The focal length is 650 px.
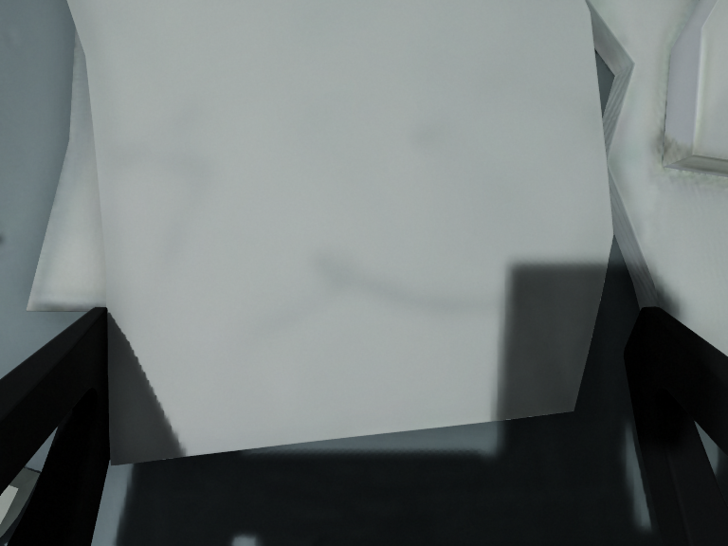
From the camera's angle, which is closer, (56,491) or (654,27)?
(56,491)

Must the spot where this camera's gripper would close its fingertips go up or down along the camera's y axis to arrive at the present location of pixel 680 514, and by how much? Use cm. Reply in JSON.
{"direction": "down", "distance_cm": 2.9}

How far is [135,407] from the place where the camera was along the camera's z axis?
120 millimetres

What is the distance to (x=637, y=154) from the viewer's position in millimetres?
131

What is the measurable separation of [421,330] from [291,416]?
29 mm

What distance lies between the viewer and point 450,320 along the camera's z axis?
0.12 m

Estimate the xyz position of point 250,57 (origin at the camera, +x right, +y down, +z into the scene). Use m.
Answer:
(-0.021, -0.039, 0.119)

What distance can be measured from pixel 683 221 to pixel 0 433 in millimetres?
125

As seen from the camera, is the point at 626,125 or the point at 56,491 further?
the point at 626,125

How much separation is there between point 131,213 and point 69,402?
0.115 ft

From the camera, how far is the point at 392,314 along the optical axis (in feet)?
0.40

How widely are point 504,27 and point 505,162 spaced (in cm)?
2.5

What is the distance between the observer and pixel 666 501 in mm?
113

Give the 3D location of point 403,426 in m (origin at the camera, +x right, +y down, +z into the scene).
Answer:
(0.007, 0.028, 0.121)

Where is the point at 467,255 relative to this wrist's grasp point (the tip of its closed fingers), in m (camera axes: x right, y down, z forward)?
(0.017, -0.014, -0.005)

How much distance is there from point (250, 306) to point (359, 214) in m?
0.03

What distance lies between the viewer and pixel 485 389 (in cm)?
12.1

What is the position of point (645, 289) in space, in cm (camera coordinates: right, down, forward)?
(5.9, 0.3, 13.6)

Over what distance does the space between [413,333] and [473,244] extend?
0.02m

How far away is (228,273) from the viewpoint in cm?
12.0

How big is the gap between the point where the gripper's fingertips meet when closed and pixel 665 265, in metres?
0.06

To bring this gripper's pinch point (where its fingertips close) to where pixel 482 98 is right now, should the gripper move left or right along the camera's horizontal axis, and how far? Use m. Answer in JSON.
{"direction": "right", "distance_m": 0.019}

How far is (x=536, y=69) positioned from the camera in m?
0.12

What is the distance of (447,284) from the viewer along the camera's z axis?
0.12 m
